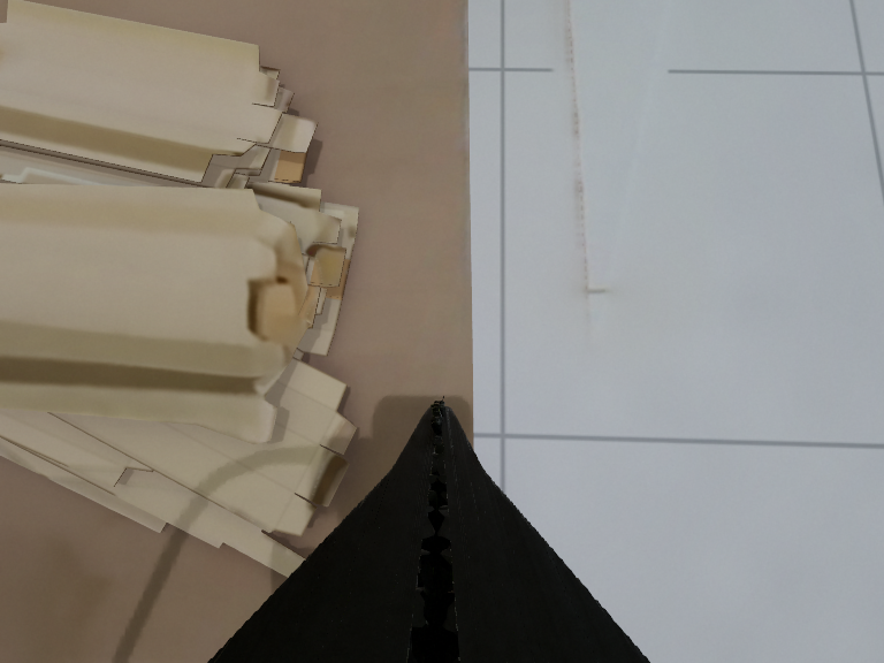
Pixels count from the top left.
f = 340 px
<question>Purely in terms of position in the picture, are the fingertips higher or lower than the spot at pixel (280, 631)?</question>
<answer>higher</answer>
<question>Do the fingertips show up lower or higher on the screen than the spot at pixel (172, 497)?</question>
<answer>higher</answer>
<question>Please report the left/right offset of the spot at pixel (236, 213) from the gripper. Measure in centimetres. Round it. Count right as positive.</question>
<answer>-9</answer>
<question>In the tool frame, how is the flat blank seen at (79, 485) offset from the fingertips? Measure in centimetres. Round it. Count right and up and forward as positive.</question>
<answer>[-16, -6, 2]</answer>
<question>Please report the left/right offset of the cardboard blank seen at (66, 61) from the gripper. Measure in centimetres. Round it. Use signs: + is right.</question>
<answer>-19</answer>
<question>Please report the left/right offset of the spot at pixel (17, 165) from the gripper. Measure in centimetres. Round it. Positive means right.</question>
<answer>-20</answer>
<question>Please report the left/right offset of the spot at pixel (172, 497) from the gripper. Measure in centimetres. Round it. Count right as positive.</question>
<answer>-12</answer>
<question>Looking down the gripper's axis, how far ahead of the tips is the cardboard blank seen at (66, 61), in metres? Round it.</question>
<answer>0.14</answer>
